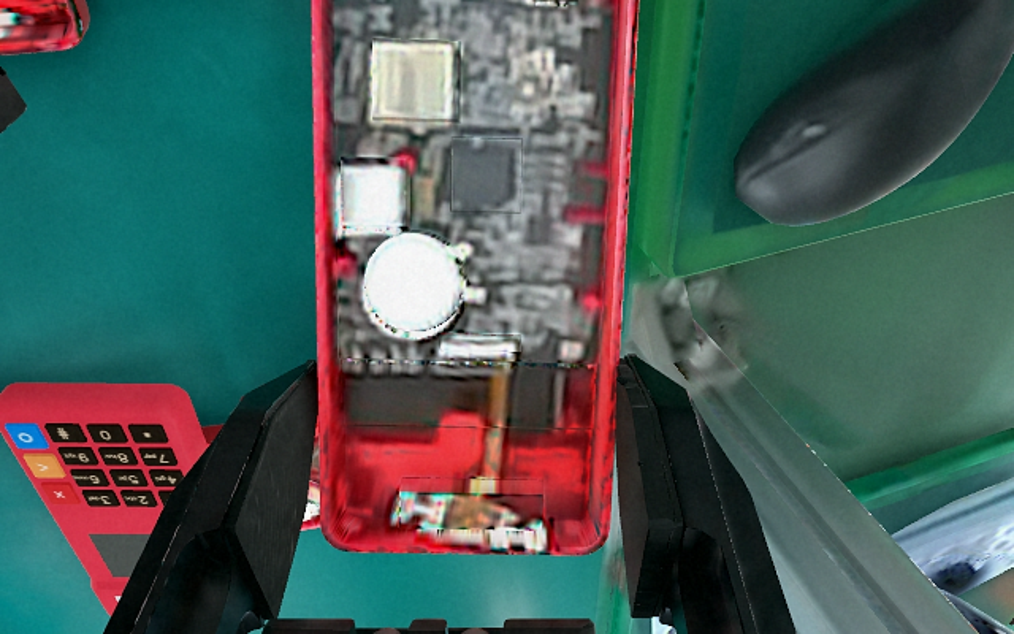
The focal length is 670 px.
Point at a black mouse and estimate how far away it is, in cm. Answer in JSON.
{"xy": [937, 73], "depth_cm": 20.5}
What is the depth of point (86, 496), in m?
0.242
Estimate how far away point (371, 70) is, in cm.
13.5
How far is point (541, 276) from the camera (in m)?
0.142
